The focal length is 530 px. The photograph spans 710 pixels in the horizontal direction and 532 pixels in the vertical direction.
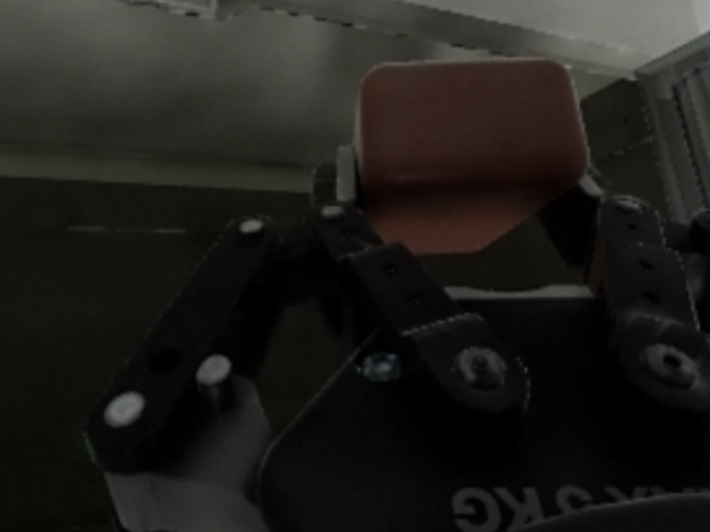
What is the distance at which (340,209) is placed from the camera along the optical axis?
0.121 meters

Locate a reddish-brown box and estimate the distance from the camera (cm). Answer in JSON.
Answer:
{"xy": [434, 136], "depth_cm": 11.9}

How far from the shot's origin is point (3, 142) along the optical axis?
13.72 inches

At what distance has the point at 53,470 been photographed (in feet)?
1.167

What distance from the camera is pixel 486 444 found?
0.247 feet

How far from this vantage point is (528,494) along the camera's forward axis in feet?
0.238

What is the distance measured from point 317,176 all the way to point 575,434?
0.093 m

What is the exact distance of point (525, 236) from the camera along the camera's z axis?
33.1 centimetres

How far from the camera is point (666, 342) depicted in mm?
81

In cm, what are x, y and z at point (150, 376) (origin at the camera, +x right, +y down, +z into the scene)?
(-3.1, 1.4, 8.5)

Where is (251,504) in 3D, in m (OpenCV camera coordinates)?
(-0.014, 0.029, 0.080)

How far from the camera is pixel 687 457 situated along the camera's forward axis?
7.7 cm
